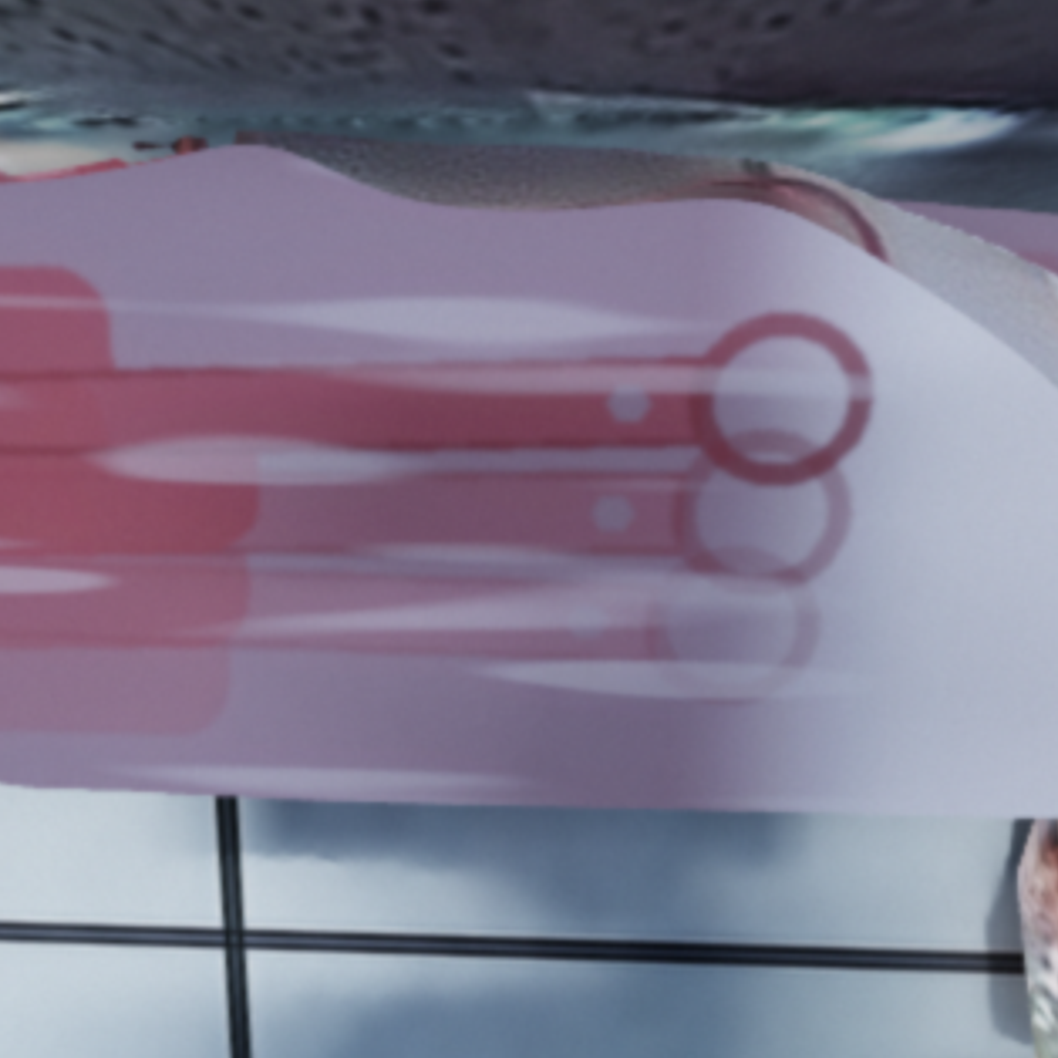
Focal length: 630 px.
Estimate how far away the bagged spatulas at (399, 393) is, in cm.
12.0
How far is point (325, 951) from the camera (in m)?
0.171
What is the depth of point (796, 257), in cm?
11.3
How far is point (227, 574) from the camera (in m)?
0.121
